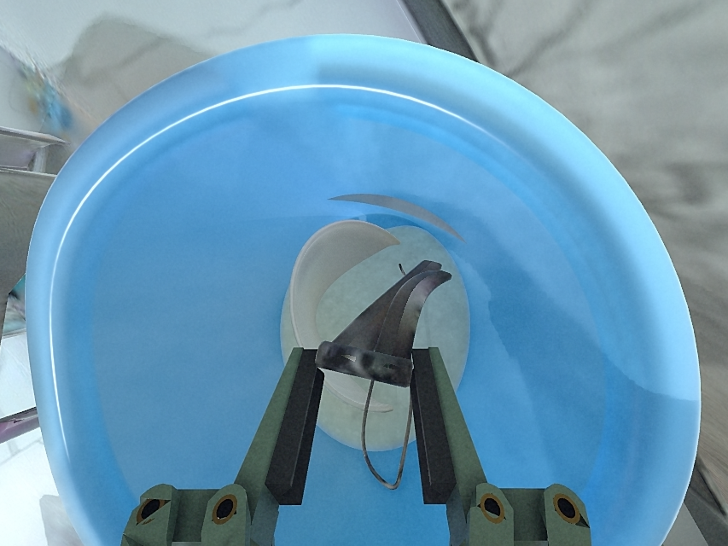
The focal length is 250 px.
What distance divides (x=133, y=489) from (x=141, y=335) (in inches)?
3.76

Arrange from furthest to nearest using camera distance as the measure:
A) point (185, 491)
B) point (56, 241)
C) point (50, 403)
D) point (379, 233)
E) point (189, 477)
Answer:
point (379, 233) > point (189, 477) > point (50, 403) > point (56, 241) > point (185, 491)

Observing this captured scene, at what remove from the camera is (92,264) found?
14.8cm

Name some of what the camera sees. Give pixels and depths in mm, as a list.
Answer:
- curved metal wire [396, 485]: 215 mm

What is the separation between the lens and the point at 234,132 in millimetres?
127

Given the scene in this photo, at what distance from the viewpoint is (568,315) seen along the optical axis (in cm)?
12.7

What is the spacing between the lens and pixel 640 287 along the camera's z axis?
9.0cm

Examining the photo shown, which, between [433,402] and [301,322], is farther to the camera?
[301,322]

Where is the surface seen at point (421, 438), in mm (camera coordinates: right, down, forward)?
(23, 65, 99)

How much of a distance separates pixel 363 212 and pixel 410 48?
0.941ft

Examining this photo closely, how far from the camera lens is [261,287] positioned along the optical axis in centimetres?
32.0

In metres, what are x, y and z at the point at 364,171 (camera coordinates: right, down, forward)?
(0.001, -0.075, 0.188)

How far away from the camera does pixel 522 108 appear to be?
0.287ft

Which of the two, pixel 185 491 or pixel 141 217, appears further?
pixel 141 217

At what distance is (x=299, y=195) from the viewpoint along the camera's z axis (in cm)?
23.5

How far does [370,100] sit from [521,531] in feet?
0.481

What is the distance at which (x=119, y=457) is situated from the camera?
17.0 cm

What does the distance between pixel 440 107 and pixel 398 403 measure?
11.01 inches
